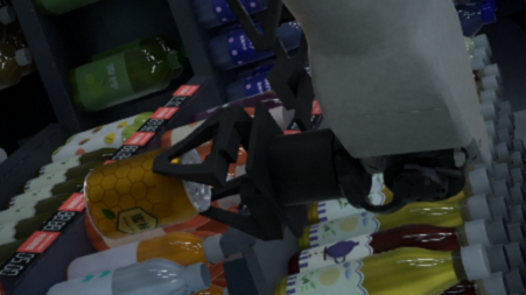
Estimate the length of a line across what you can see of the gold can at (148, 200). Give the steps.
Physical size ~ 6.5 cm
Edges: (135, 155), (157, 229)
Size in the image = sqrt((157 - 135)**2 + (229 - 155)**2) = 77 px
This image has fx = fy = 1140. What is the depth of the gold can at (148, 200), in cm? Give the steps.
Distance from the camera = focal length * physical size / size in the image = 1140 * 6.5 / 77 = 96.2 cm
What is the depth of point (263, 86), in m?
2.14
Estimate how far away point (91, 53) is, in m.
2.38
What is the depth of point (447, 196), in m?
0.87
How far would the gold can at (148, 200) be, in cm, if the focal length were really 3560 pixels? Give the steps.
Distance from the camera = focal length * physical size / size in the image = 3560 * 6.5 / 77 = 300.5 cm
